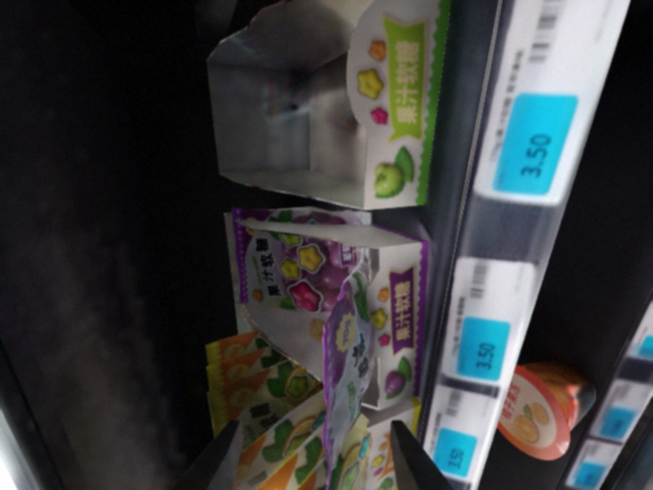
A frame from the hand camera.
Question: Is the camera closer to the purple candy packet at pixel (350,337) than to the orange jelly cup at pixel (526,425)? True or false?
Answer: True

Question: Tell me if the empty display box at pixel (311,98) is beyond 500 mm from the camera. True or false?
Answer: False

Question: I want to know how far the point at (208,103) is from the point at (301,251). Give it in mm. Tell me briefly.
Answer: ~272 mm

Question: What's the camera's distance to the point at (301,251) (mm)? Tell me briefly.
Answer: About 233 mm.

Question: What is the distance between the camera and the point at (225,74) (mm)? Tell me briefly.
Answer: Depth: 273 mm.

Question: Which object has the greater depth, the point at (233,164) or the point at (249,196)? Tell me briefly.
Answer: It would be the point at (249,196).

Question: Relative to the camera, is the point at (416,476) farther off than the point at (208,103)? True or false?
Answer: False

